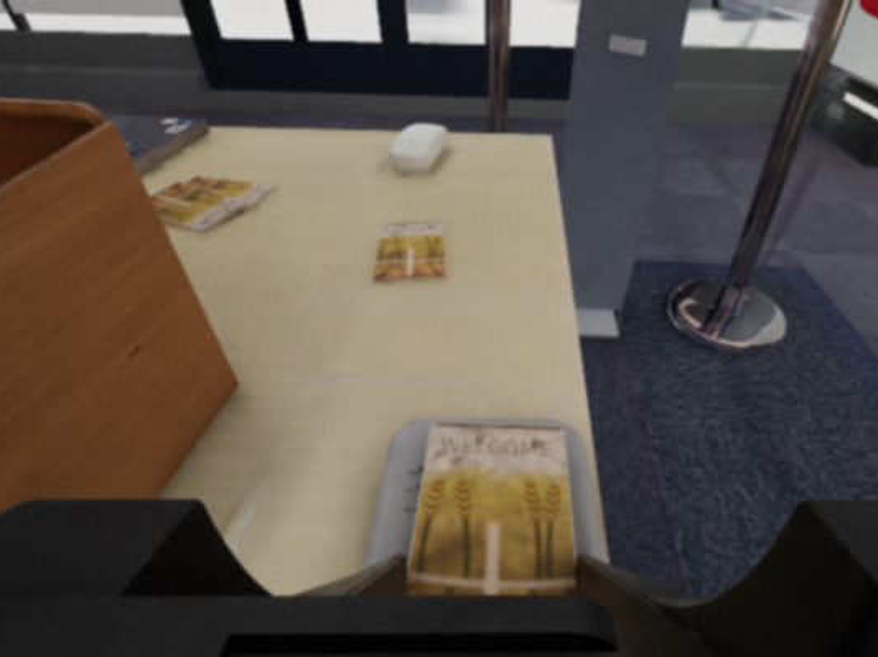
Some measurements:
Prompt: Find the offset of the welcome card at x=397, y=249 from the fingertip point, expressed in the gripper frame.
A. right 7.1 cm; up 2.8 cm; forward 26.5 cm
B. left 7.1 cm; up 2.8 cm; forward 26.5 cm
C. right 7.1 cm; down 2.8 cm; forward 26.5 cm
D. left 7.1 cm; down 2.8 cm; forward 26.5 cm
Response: B. left 7.1 cm; up 2.8 cm; forward 26.5 cm

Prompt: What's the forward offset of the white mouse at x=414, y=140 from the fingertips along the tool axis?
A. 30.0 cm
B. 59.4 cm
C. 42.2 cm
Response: C. 42.2 cm

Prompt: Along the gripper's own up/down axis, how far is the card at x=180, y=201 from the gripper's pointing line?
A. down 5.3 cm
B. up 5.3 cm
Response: B. up 5.3 cm

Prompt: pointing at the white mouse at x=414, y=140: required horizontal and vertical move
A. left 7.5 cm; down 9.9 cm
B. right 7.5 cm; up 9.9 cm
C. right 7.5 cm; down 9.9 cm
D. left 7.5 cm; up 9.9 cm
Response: D. left 7.5 cm; up 9.9 cm

